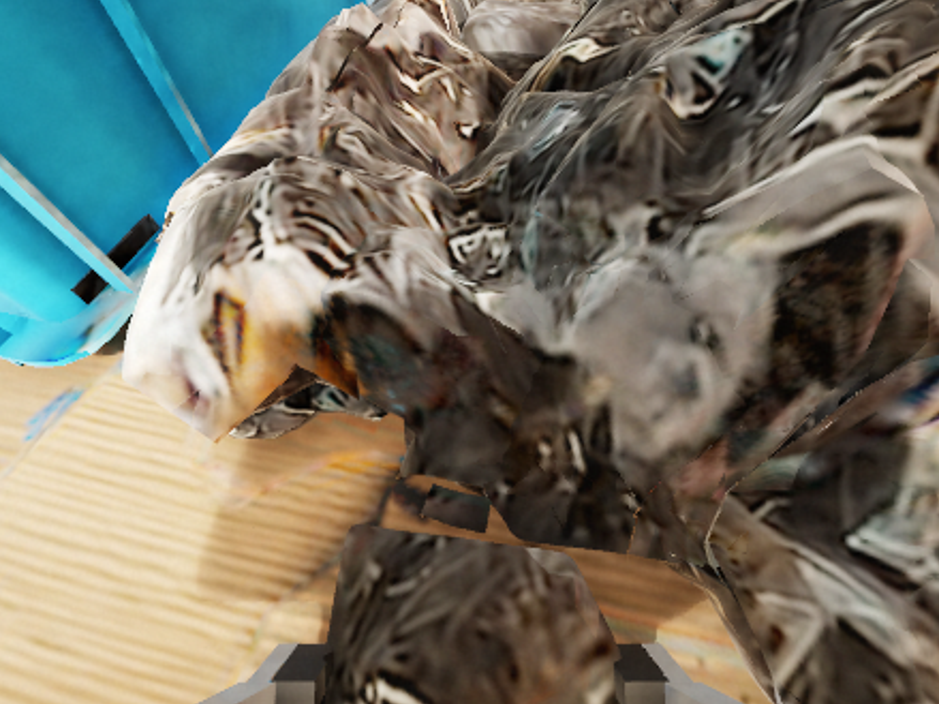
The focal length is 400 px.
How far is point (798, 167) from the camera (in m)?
0.078
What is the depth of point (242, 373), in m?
0.108
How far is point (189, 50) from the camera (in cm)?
17.6
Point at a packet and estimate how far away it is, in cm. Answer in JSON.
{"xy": [574, 497], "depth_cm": 11.0}
